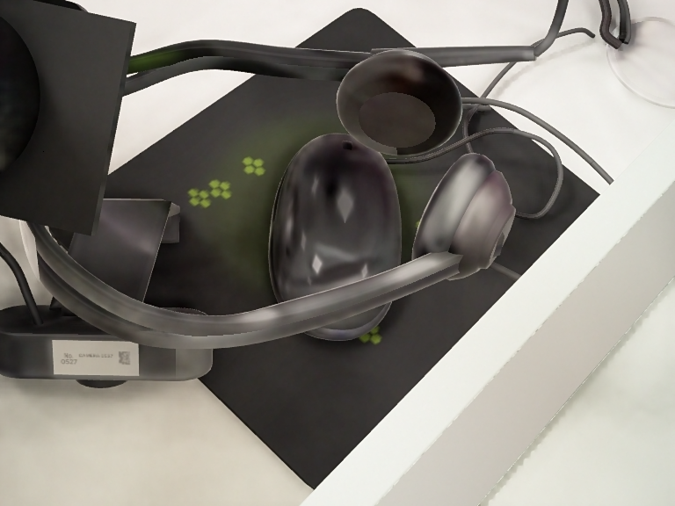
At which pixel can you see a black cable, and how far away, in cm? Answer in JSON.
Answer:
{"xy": [25, 289], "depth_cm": 48.2}

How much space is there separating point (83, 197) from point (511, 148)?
0.999 feet

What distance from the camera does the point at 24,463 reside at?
0.480 metres

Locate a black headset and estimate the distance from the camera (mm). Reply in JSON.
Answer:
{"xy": [468, 244], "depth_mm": 427}

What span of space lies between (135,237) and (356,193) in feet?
0.333

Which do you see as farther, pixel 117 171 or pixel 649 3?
pixel 649 3

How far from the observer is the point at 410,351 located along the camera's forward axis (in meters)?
0.534

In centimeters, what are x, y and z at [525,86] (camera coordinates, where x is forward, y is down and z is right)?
(63.7, -8.9, 10.1)

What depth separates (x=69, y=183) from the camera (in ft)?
1.167

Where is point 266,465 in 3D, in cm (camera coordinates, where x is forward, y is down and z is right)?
(49.6, 8.9, -3.0)

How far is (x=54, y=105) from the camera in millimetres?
354

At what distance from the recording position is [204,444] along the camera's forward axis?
19.55 inches

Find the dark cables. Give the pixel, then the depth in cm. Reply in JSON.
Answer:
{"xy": [606, 30], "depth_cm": 65.5}

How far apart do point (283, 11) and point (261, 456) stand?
0.842 feet

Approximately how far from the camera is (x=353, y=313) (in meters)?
0.419

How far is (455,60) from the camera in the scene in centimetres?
47.6

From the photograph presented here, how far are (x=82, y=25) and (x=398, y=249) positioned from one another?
0.740ft

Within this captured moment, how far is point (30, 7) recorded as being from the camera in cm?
35.1

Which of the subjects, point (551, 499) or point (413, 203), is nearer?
point (551, 499)

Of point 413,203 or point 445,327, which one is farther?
point 413,203
